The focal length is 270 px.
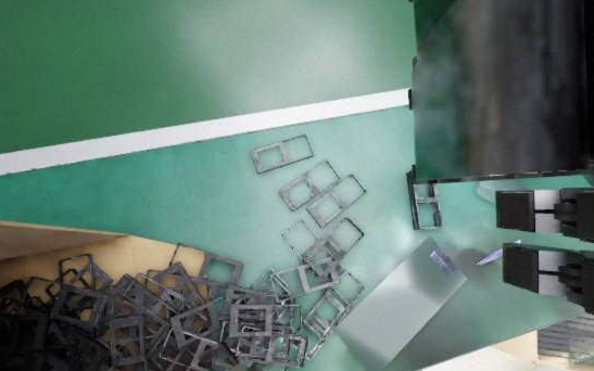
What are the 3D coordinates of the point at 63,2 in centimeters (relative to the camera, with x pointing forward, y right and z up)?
(57.4, -50.1, 39.0)

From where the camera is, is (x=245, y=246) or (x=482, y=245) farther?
(x=482, y=245)

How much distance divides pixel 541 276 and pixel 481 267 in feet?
1.71

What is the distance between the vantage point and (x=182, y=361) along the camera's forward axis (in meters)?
0.45

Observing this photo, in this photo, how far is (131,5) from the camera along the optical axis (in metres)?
0.60

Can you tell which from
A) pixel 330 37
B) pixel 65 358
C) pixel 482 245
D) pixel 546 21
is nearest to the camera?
pixel 546 21

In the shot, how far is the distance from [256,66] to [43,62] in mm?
429

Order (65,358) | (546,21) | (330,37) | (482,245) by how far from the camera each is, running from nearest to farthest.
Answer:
(546,21) < (65,358) < (482,245) < (330,37)

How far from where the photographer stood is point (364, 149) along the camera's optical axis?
59.7 cm

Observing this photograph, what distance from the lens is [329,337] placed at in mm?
497

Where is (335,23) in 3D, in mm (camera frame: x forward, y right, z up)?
(665, 89, 388)

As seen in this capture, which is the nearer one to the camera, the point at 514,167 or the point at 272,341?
the point at 514,167

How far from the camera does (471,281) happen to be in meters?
0.56

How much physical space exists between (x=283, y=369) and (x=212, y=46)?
675 millimetres

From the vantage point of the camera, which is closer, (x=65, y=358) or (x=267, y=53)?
(x=65, y=358)

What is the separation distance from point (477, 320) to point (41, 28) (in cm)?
107.7

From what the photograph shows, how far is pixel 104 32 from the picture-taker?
573mm

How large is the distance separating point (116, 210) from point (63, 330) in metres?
0.21

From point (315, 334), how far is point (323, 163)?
0.34 m

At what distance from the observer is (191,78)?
57.8 centimetres

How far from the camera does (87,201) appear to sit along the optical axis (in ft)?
1.60

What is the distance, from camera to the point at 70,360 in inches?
16.01

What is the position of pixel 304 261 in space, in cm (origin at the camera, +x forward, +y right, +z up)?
(51.5, 1.3, -14.9)
